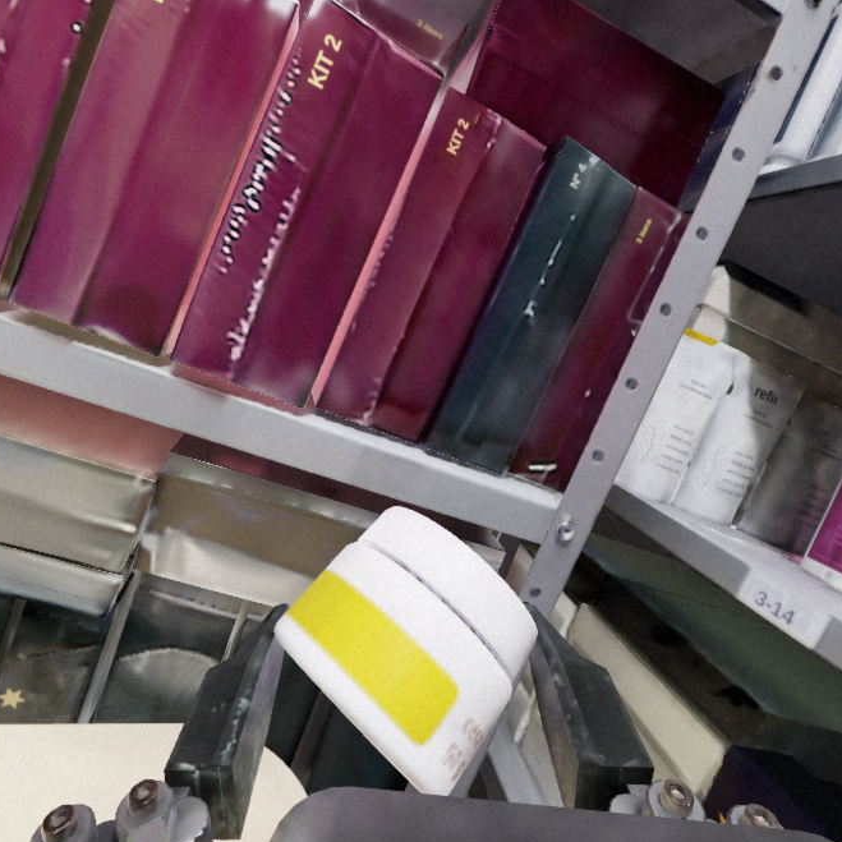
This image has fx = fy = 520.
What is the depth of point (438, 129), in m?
0.304
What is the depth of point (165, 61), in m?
0.261
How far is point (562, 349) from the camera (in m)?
0.347
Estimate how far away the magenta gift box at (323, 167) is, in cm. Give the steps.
Actual size ≈ 20.6 cm
Edges: (233, 384), (380, 32)
Apparent size = sqrt((380 - 233)^2 + (384 - 32)^2) = 381 px
Distance from the camera = focal length * actual size / apparent size = 520 * 20.6 / 381 = 28.1 cm
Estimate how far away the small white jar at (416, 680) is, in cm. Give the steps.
Actual size ≈ 5.7 cm
Edges: (315, 579), (480, 744)
Apparent size = sqrt((480 - 315)^2 + (744 - 579)^2) = 233 px
Distance from the camera = focal length * actual size / apparent size = 520 * 5.7 / 233 = 12.7 cm
